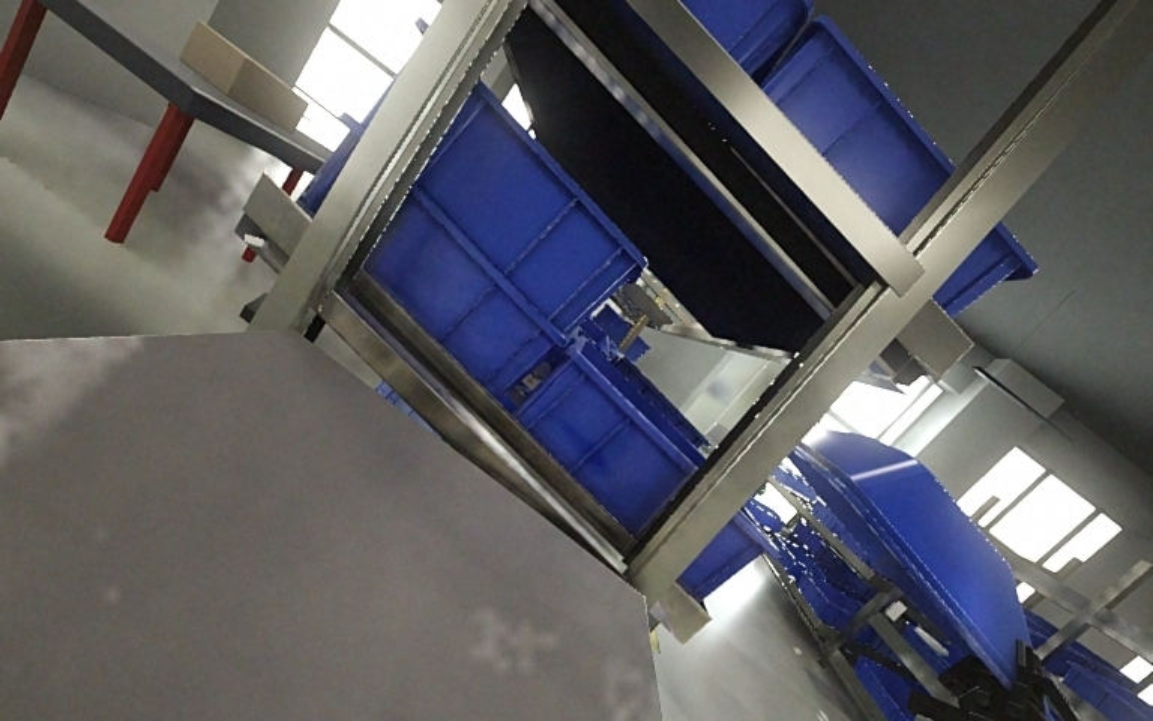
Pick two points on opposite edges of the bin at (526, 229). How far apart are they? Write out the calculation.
Actual size ~ 16.8 cm
Opposite edges: (481, 250), (565, 172)
Apparent size = sqrt((565 - 481)**2 + (250 - 172)**2) = 115 px
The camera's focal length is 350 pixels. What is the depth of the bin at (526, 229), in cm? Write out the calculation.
Distance = focal length * actual size / apparent size = 350 * 16.8 / 115 = 51.1 cm
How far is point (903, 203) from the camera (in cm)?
49.7
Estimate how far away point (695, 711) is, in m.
1.47
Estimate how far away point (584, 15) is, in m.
0.45
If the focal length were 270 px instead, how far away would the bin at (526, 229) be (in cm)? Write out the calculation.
Distance = focal length * actual size / apparent size = 270 * 16.8 / 115 = 39.4 cm
